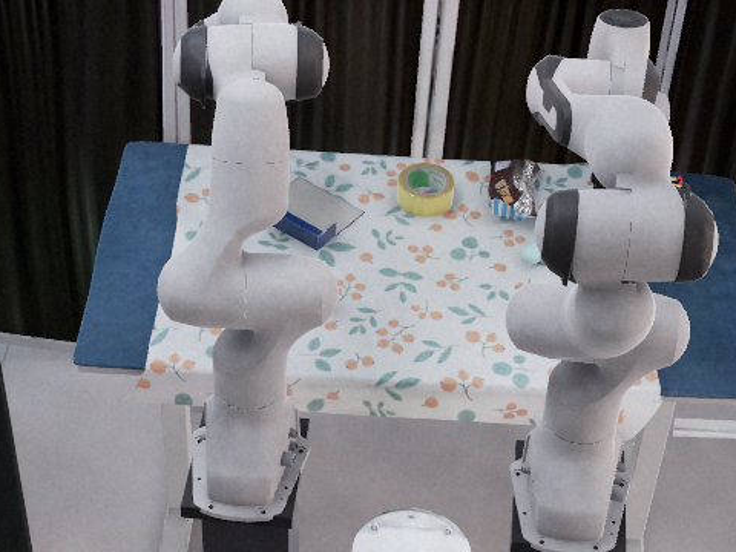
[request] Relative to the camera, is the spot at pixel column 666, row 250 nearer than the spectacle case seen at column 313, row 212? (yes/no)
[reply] yes
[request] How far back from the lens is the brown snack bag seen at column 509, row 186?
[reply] I'd estimate 2.98m.
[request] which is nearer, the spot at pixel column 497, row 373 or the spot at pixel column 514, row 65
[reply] The spot at pixel column 497, row 373 is the nearer one.
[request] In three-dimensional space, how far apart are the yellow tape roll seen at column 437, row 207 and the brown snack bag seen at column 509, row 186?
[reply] Approximately 0.14m.
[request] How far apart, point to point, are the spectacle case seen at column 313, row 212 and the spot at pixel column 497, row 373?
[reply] Just about 0.51m.
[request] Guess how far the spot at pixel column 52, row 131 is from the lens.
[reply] Maybe 3.23m.
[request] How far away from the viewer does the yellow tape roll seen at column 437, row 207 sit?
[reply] Looks like 2.97m.
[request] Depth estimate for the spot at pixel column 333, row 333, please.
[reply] Somewhere near 2.75m.
